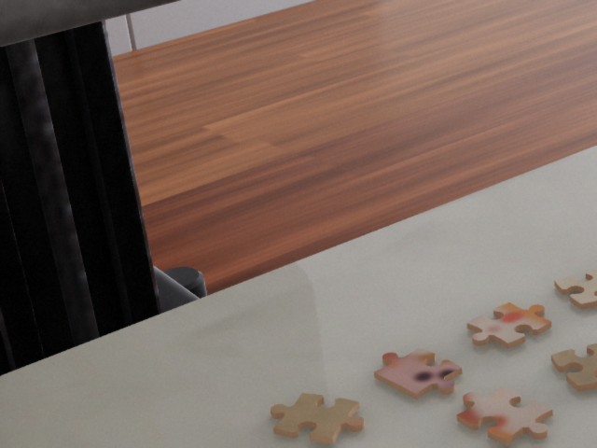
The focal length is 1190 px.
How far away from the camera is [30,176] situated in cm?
61.2

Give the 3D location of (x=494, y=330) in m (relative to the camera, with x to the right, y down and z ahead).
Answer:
(0.057, 0.031, 0.346)

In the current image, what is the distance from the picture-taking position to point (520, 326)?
34.7 cm

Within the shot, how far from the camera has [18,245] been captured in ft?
2.030

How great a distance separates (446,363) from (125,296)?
1.133ft

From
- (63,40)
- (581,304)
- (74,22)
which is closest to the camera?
(581,304)

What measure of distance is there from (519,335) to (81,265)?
0.336m

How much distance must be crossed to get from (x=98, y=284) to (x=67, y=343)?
0.121ft

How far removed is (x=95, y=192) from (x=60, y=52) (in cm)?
7.8

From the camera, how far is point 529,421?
30.2cm

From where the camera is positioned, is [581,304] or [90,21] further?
[90,21]

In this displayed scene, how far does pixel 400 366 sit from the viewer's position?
0.334 m

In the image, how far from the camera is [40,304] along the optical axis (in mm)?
635

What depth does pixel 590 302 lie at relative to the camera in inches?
13.93

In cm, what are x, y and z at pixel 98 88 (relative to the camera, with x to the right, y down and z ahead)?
(-10.1, -6.9, 60.1)

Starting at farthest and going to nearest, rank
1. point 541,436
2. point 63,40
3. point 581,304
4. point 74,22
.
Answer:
point 63,40 > point 74,22 > point 581,304 > point 541,436

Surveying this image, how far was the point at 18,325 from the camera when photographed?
615mm

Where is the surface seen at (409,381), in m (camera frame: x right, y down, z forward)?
(0.030, 0.043, 0.326)

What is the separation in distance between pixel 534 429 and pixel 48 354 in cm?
39.9

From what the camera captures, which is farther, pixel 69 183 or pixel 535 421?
pixel 69 183

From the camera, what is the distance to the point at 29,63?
1.899 feet

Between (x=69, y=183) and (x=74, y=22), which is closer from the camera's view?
(x=74, y=22)

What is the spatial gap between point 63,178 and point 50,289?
0.215 feet
